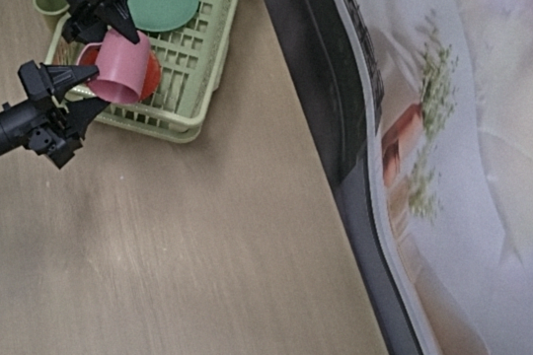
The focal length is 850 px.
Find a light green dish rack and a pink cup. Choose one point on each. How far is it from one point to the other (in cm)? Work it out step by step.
Light green dish rack: pixel (195, 76), depth ≈ 157.6 cm
Pink cup: pixel (117, 80), depth ≈ 117.1 cm
Offset across the image ≈ 11.8 cm
Depth offset = 157.6 − 117.1 = 40.5 cm
Total distance = √(offset across the image² + depth offset²) = √(11.8² + 40.5²) = 42.2 cm
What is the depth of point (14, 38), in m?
1.62
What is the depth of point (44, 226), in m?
1.44
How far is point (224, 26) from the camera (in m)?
1.47
